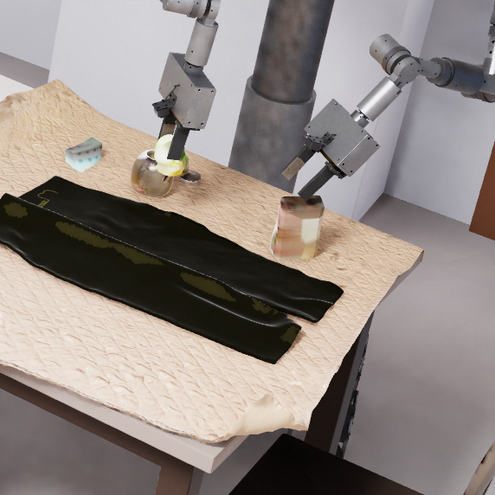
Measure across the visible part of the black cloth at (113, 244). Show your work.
Real size ≈ 59.0 cm
Opposite edges: (0, 199), (286, 314)
Size in pixels = √((286 − 0)² + (314 − 199)²) = 308 px
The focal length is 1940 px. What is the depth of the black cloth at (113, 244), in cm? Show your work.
Distance from the camera = focal length × real size ÷ size in pixels = 1940 × 59.0 ÷ 308 = 371.6 cm
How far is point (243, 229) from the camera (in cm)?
382.2
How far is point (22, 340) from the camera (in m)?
3.330
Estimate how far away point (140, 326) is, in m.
3.443
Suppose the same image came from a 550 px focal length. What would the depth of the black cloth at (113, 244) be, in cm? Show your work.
Distance from the camera = focal length × real size ÷ size in pixels = 550 × 59.0 ÷ 308 = 105.4 cm
